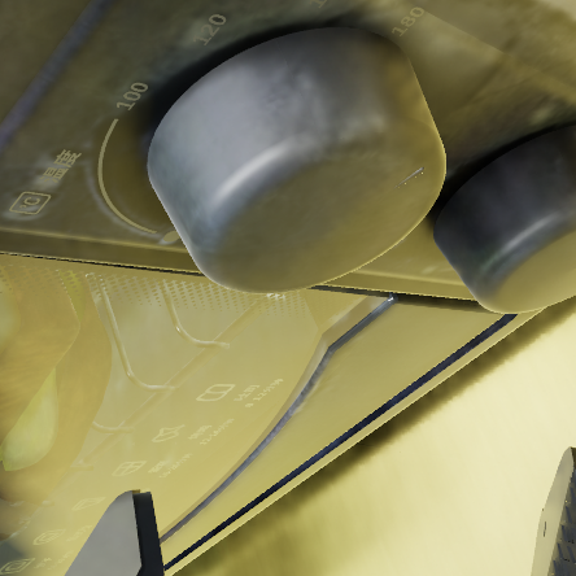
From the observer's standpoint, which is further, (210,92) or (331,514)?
(331,514)

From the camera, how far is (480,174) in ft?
0.53

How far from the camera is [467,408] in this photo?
0.28m

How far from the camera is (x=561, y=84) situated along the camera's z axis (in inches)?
5.84

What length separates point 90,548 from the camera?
117 mm

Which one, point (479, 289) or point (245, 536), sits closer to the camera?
point (479, 289)

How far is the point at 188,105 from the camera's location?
0.378 feet

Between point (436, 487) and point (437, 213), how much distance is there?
135 millimetres

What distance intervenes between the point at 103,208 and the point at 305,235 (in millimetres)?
29

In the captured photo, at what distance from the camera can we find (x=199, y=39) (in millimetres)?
109

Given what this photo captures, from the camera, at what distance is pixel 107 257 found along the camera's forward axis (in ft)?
0.47

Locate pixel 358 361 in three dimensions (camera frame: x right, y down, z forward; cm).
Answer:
(1.6, 1.7, 22.1)

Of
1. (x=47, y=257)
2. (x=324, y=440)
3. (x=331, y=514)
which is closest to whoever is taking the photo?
(x=47, y=257)

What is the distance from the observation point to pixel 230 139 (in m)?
0.11

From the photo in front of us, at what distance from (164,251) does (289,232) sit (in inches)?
1.28

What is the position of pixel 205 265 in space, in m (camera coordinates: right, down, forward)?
(-0.010, -0.003, 0.122)

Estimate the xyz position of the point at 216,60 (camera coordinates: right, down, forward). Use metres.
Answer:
(-0.008, -0.027, 0.113)

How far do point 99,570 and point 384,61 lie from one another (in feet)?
0.23

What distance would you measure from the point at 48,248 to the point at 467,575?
184 millimetres

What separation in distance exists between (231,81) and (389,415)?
16.6 centimetres

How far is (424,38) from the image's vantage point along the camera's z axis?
0.12 meters

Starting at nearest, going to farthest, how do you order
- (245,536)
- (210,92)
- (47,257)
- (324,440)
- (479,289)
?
1. (210,92)
2. (47,257)
3. (479,289)
4. (324,440)
5. (245,536)

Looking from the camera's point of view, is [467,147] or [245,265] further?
[467,147]
